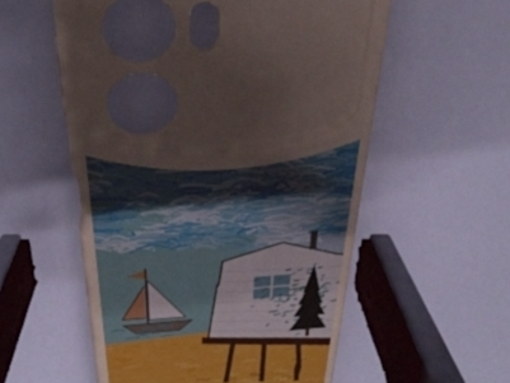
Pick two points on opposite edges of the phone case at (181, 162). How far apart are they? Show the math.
True size ≈ 8.0 cm
Edge pixels: (71, 162), (366, 162)
Size in pixels = 366 − 71 = 295 px
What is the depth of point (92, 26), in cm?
13.6
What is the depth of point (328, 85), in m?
0.15
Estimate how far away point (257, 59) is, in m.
0.14
